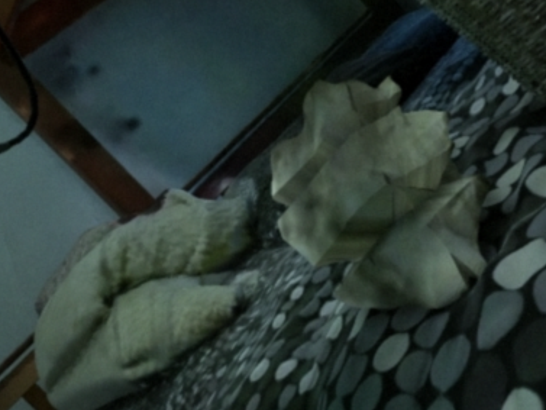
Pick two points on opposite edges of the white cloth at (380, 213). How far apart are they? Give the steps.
Real span ≈ 20.8 cm
Edges: (380, 82), (380, 308)
Apparent span = 308 − 82 = 226 px
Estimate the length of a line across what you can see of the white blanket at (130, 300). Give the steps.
Real span ≈ 42.5 cm
Edges: (34, 350), (256, 237)
Apparent span = √((256 − 34)² + (350 − 237)²) = 249 px
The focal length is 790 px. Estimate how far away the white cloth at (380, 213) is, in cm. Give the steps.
Depth = focal length × real span / apparent span = 790 × 20.8 / 226 = 72.7 cm
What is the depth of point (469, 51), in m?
1.406
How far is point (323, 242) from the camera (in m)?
0.719
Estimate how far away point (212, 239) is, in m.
1.402
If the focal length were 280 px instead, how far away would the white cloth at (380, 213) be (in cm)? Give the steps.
Depth = focal length × real span / apparent span = 280 × 20.8 / 226 = 25.8 cm
